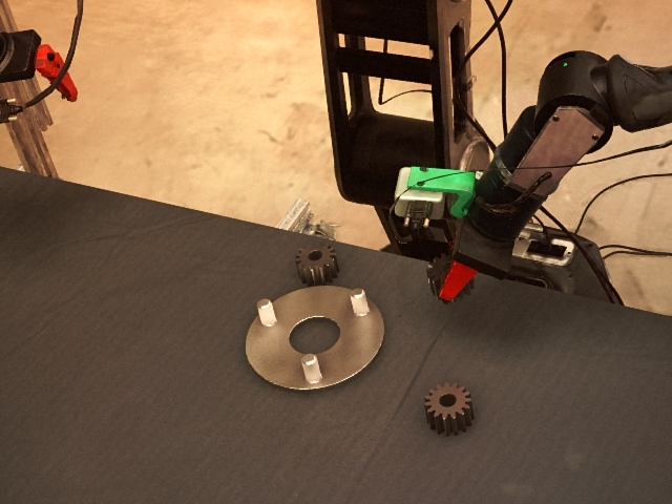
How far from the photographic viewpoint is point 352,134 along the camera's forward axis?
164.3 centimetres

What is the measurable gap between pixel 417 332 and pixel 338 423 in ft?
0.42

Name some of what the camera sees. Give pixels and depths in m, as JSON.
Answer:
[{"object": "silver round plate", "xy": [353, 315], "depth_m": 1.242}]

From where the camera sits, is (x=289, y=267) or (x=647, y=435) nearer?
(x=647, y=435)

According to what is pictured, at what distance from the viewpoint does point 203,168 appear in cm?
295.8

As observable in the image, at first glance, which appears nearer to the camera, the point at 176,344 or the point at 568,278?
the point at 176,344

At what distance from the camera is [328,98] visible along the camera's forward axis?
1.60 meters

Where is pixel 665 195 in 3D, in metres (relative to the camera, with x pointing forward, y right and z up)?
(2.631, 0.686, 0.117)

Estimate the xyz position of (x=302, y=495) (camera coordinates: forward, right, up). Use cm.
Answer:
(110.2, -2.9, -21.2)

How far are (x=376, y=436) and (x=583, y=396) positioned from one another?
0.620 feet

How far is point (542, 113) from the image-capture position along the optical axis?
0.99 meters

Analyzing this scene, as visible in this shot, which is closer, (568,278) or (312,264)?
(312,264)

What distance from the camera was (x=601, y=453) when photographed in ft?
3.55

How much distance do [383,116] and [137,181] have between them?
139.4 cm

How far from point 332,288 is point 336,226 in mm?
1331

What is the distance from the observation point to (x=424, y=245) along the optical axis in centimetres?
183.2

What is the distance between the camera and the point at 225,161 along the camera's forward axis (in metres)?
2.96

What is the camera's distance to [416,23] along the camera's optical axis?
148.4 cm
